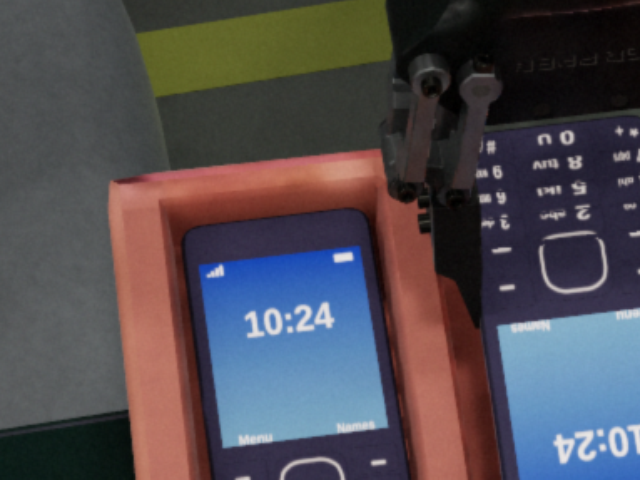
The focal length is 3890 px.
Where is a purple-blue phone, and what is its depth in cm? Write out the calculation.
Position in the image: (269, 420)
Endpoints: (195, 366), (389, 341)
Span in pixels = sqrt((389 - 195)^2 + (366 - 341)^2) = 196 px
Physical span: about 5.5 cm
Depth = focal length * physical span / span in pixels = 3890 * 5.5 / 196 = 109.2 cm
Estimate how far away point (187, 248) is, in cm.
111.6
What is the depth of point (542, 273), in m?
1.061
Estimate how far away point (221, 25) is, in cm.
208.2
